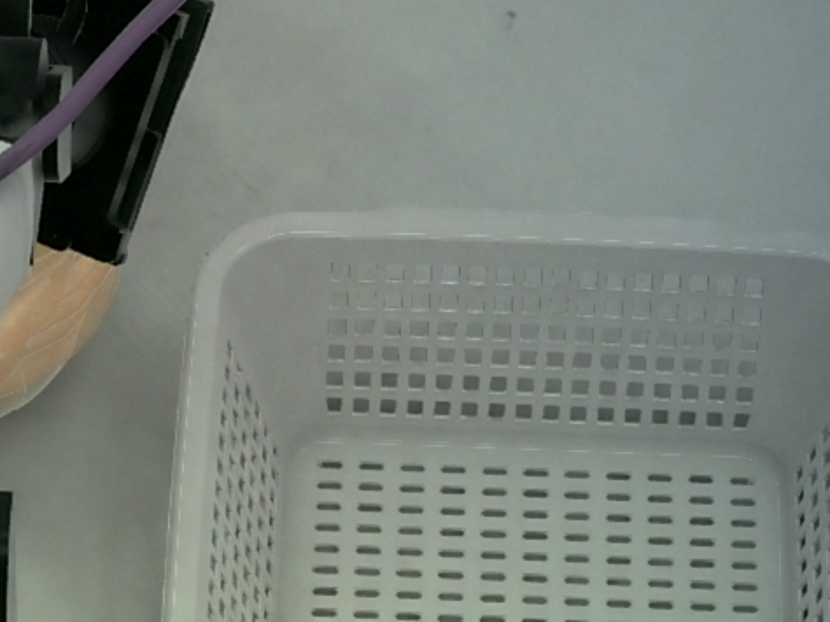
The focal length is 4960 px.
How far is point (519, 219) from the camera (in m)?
1.868
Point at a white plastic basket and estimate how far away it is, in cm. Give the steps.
Position in the image: (260, 263)
Opposite edges: (495, 210), (495, 616)
Size in the image = 616 - 210 = 406 px
Physical size ≈ 15.5 cm
Distance from the camera = focal length × physical size / size in the image = 4960 × 15.5 / 406 = 189.4 cm
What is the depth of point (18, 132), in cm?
153.7
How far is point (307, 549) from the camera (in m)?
1.899
